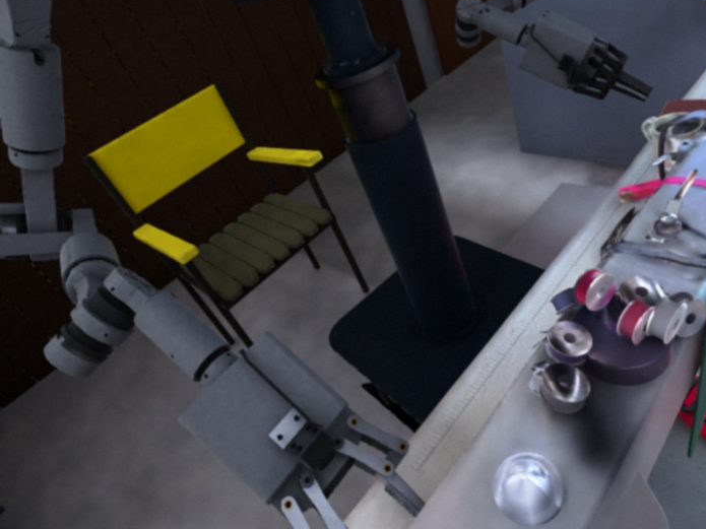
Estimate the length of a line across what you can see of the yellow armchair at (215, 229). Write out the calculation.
Real span ~ 58.9 cm
Endpoints: (162, 260), (314, 174)
Span in pixels = sqrt((314 - 162)**2 + (260 - 174)**2) = 175 px
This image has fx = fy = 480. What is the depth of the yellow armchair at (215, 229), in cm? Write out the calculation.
Depth = focal length * real span / span in pixels = 480 * 58.9 / 175 = 161.6 cm
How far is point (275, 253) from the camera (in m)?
1.472
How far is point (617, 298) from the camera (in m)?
0.250
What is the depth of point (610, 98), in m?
1.811
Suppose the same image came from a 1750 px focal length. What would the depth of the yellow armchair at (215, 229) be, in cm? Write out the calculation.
Depth = focal length * real span / span in pixels = 1750 * 58.9 / 175 = 589.0 cm
